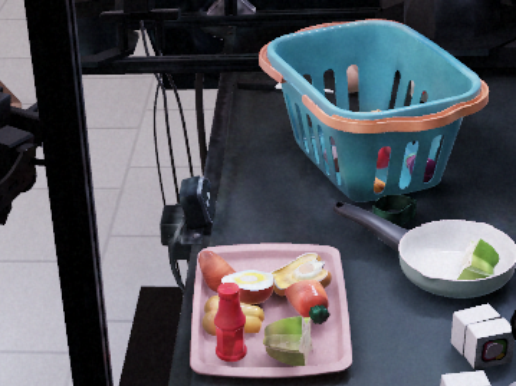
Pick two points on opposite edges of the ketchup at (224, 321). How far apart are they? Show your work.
True size ~ 2.9 cm
Edge pixels: (214, 322), (245, 321)
Apparent size = sqrt((245 - 214)**2 + (322 - 321)**2) = 31 px
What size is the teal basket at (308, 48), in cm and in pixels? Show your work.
True size ~ 19.5 cm
Edge pixels: (309, 156), (427, 38)
Apparent size = sqrt((427 - 309)**2 + (156 - 38)**2) = 167 px
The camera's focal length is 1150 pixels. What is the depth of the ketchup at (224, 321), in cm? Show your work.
Distance = focal length * true size / apparent size = 1150 * 2.9 / 31 = 107.6 cm
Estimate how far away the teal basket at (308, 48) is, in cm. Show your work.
Distance = focal length * true size / apparent size = 1150 * 19.5 / 167 = 134.3 cm
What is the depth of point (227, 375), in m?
1.043
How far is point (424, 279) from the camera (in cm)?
112.3
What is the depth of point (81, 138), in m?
0.570
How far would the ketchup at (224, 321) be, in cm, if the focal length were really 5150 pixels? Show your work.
Distance = focal length * true size / apparent size = 5150 * 2.9 / 31 = 481.8 cm
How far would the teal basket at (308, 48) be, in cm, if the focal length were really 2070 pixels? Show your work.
Distance = focal length * true size / apparent size = 2070 * 19.5 / 167 = 241.7 cm
